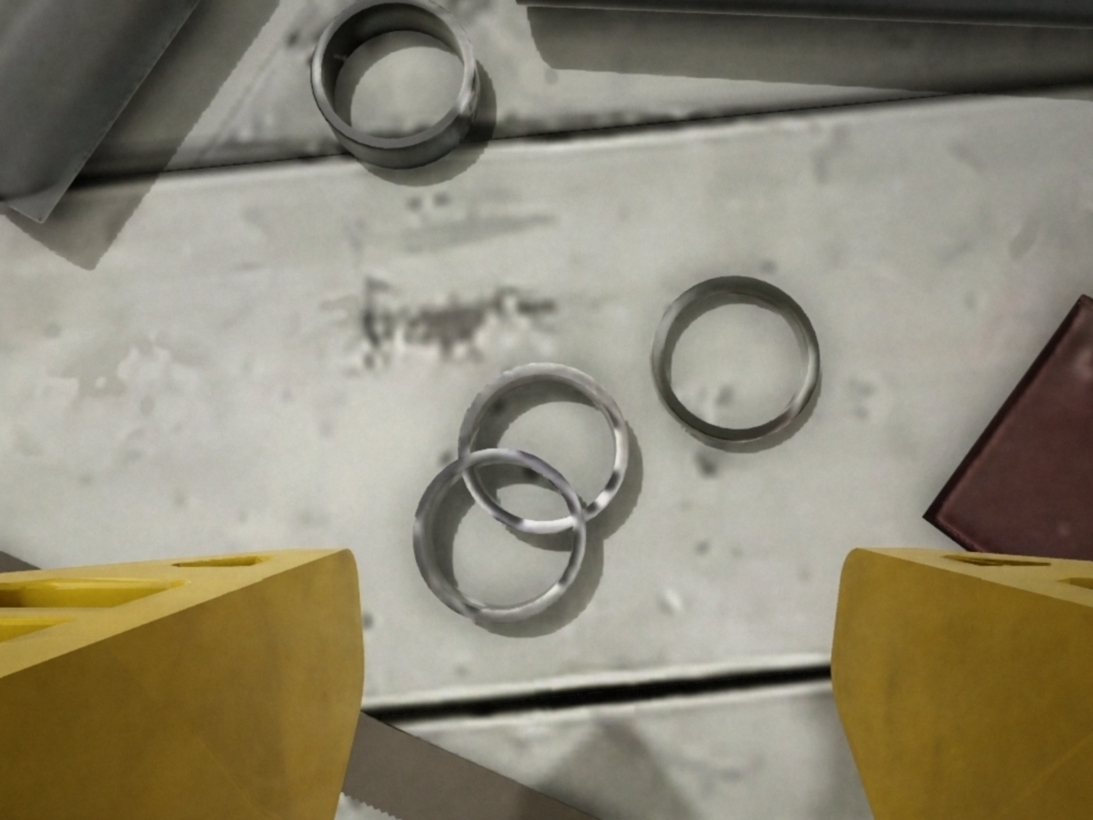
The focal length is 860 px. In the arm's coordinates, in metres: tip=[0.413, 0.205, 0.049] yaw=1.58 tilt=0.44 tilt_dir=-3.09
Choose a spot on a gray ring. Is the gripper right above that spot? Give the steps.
Gray ring: pixel (330, 64)
Where the gripper would land: (580, 565)
Gap right in the picture: about -0.046 m
Gap up in the picture: about 0.089 m
Picture right, in the arm's axes = (cos(yaw), sin(yaw)) = (cos(1.58), sin(1.58)) = (-0.009, 1.000)
Picture up, in the arm's axes = (-sin(yaw), cos(yaw)) = (-1.000, -0.009)
Move = gap right * picture right + gap up * picture up = -0.046 * (-0.009, 1.000) + 0.089 * (-1.000, -0.009) = (-0.089, -0.047) m
Target = tip + move = (0.413, 0.205) + (-0.089, -0.047) = (0.324, 0.158) m
Distance to move = sqrt((-0.089)^2 + (-0.047)^2) = 0.101 m
Lined up (within 0.02 m)? 0.101 >= 0.02, so no
